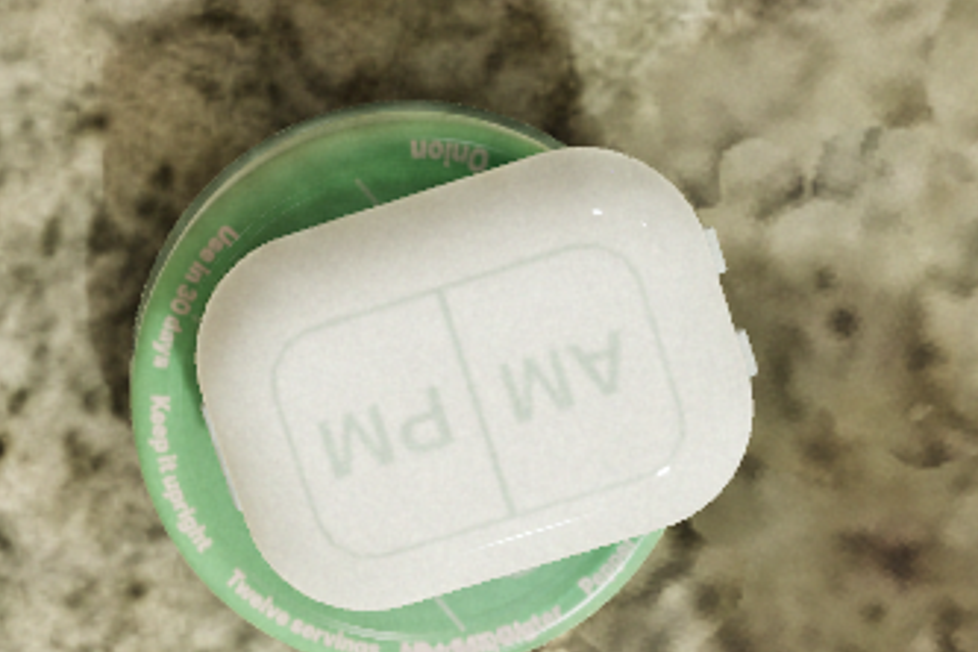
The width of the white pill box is 5.9 centimetres.
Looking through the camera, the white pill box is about 19.9 centimetres away.
